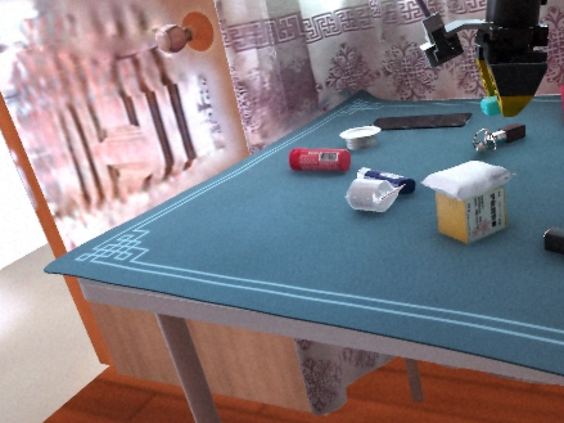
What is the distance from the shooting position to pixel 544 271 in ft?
1.587

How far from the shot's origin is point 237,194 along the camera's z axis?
825mm

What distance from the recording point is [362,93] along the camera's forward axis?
1227mm

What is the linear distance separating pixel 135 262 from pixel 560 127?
64.5 cm

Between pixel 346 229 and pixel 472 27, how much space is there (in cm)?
25.9

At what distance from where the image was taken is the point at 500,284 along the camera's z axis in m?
0.477

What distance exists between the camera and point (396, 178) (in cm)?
71.0

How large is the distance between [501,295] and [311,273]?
18.2 cm

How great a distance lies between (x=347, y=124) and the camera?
1.104 meters

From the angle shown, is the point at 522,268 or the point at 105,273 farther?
the point at 105,273

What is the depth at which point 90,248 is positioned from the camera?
29.04 inches

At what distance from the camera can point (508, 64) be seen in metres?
0.603

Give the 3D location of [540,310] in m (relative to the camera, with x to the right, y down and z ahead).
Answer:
(0.199, 0.076, 0.432)

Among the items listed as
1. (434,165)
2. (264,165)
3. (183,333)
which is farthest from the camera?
(264,165)

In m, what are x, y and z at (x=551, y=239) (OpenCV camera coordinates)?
(0.244, 0.026, 0.507)

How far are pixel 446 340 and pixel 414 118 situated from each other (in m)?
0.691

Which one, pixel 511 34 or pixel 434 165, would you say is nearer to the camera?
pixel 511 34
